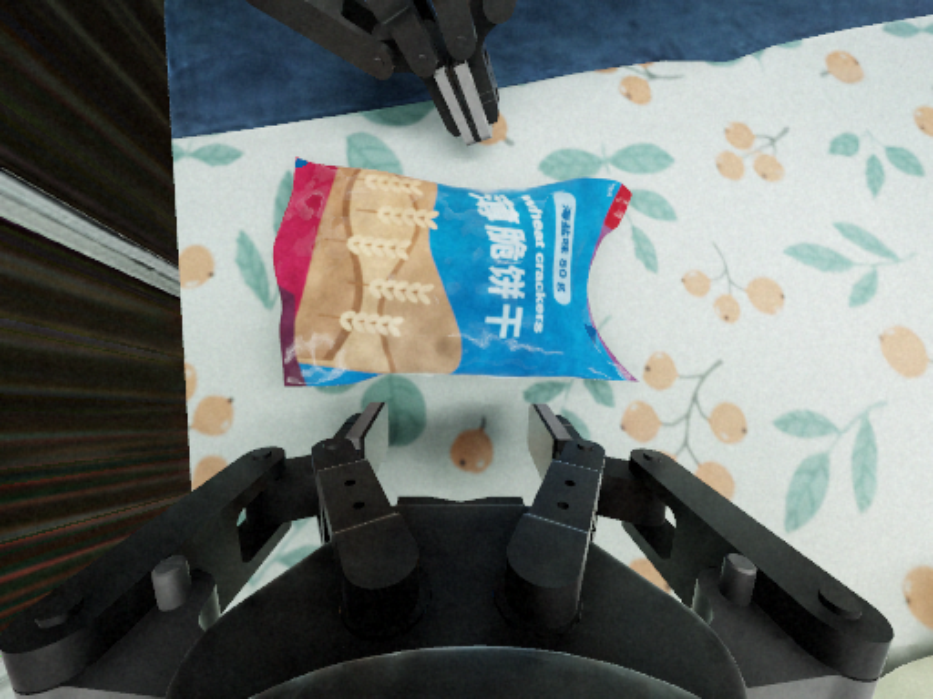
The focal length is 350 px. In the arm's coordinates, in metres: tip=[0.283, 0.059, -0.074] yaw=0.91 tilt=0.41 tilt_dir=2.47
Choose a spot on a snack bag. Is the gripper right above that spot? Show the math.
Snack bag: pixel (491, 253)
Going straight down, the gripper lands at: (458, 423)
Gap right in the image ≈ 0.013 m
Gap up in the image ≈ 0.075 m
Image right, in the arm's axes = (cos(yaw), sin(yaw)) = (cos(0.91), sin(0.91)) = (0.614, 0.790)
Image up, in the arm's axes = (-sin(yaw), cos(yaw)) = (-0.790, 0.614)
Move = gap right * image right + gap up * image up = 0.013 * (0.614, 0.790) + 0.075 * (-0.790, 0.614) = (-0.051, 0.056) m
New position = tip + move = (0.283, 0.059) + (-0.051, 0.056) = (0.232, 0.115) m
Length of the move = sqrt((-0.051)^2 + 0.056^2) = 0.076 m
Lined up (within 0.02 m)? 0.076 >= 0.02, so no
